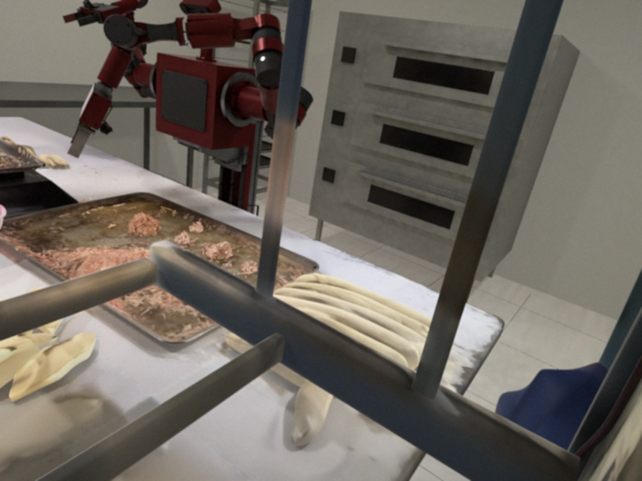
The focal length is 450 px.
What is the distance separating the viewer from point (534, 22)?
31.7 centimetres

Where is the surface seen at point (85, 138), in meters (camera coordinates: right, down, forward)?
(-0.540, -0.233, 1.027)

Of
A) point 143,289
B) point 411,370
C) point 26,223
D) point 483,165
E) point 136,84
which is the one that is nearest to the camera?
point 483,165

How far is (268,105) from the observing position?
1.176 metres

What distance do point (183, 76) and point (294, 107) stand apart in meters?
1.191

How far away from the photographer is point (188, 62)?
4.858 ft

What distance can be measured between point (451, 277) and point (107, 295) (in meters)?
0.442

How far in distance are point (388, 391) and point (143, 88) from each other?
1.646m

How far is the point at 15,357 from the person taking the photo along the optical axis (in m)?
0.623

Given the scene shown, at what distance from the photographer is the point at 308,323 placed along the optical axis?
20.54 inches

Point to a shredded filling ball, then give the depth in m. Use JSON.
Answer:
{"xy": [147, 223], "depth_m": 1.084}

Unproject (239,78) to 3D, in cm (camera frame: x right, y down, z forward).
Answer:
(-26.2, -52.5, 145.4)

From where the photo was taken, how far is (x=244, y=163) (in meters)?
1.778

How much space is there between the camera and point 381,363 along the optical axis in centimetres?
47.6

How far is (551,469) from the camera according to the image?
38.3 cm

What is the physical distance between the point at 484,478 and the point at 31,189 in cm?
112.4

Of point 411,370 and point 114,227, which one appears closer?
point 411,370
